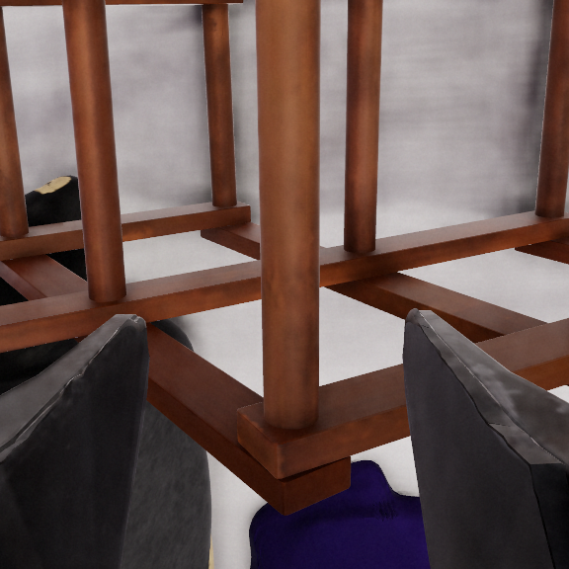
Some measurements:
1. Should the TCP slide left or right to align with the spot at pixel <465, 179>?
Should be right.
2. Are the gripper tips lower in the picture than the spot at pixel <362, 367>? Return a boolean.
False.
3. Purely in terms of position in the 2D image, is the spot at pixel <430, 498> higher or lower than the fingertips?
In the 2D image, the spot at pixel <430, 498> appears lower than the fingertips.
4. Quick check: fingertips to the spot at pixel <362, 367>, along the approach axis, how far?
Something like 126 mm.
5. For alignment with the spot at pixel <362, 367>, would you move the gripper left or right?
Right, that's it.
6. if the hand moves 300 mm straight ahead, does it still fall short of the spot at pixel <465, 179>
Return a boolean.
False
